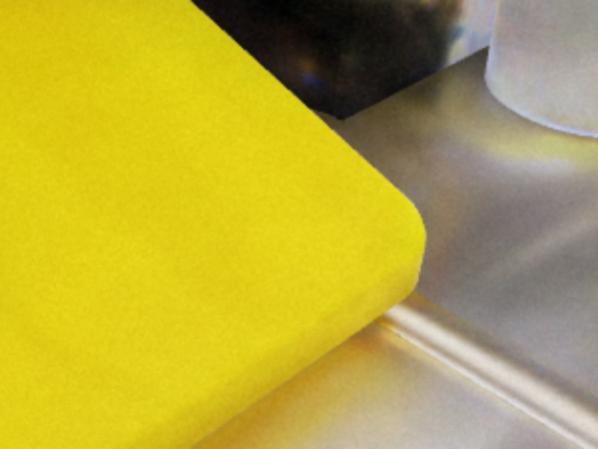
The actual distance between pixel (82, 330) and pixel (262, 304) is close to 50 mm.
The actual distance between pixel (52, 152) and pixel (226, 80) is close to 72 mm.
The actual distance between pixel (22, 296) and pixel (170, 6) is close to 142 mm.
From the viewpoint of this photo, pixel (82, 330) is 258 mm away.
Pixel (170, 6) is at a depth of 363 mm.
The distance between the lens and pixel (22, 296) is 259 mm.
